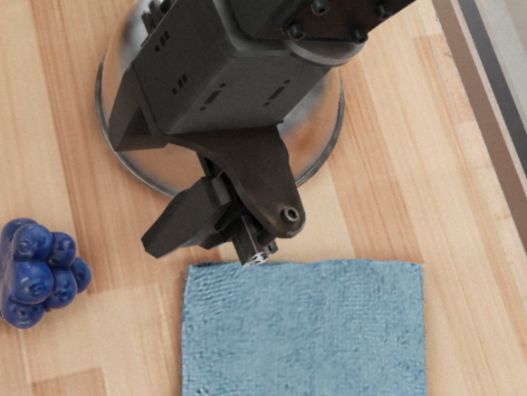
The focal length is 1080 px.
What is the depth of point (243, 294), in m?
0.48
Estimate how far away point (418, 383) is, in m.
0.47
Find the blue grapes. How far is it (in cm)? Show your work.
Pixel: (23, 282)
Opposite edges: (4, 224), (54, 309)
Size in the image = sqrt((54 - 4)^2 + (309 - 224)^2) = 99 px
True size: about 4.2 cm
Depth = focal length * true size / size in the image = 1080 * 4.2 / 99 = 45.8 cm
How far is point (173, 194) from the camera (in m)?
0.49
